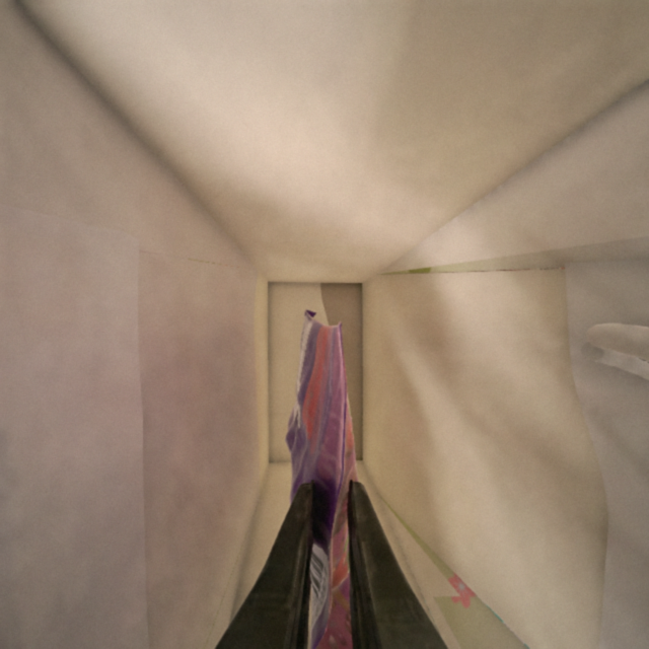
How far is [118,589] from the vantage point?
0.198ft

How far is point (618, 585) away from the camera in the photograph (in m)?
0.081

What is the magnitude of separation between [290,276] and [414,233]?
14.9cm

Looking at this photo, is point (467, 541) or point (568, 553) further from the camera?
point (467, 541)

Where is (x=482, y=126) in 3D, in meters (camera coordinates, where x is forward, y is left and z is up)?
(0.053, -0.034, 0.043)

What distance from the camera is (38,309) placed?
4.5 centimetres

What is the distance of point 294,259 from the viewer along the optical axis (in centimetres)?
18.7

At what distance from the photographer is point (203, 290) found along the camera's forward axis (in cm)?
11.5

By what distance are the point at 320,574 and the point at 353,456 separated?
0.038 m

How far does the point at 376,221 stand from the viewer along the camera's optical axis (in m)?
0.110

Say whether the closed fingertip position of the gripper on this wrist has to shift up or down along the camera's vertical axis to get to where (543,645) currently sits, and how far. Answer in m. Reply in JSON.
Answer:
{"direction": "down", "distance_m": 0.067}

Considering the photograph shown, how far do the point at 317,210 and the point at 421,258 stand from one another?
8.2 centimetres

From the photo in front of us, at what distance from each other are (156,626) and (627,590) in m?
0.148

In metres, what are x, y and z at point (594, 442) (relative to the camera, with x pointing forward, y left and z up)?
(0.083, -0.091, -0.040)

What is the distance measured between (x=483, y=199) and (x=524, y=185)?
1.5 centimetres

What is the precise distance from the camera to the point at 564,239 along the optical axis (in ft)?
0.252

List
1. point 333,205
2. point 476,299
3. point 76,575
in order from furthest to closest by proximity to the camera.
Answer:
1. point 476,299
2. point 333,205
3. point 76,575

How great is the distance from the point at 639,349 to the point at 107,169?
10.2cm

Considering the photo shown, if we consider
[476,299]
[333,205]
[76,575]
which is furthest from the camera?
[476,299]

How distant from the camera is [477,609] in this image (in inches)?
4.83

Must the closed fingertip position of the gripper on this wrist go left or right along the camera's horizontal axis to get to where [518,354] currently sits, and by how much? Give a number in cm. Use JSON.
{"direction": "right", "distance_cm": 7.8}

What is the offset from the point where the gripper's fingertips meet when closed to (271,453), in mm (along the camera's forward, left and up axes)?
(198, 64, -88)

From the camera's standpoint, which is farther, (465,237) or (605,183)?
(465,237)

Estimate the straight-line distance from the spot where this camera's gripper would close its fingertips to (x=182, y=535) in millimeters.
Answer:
56

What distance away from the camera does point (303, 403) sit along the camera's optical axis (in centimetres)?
12.1

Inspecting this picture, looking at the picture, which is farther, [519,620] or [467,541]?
[467,541]

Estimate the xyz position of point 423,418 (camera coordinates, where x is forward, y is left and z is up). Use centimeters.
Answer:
(18.7, -7.5, -7.1)
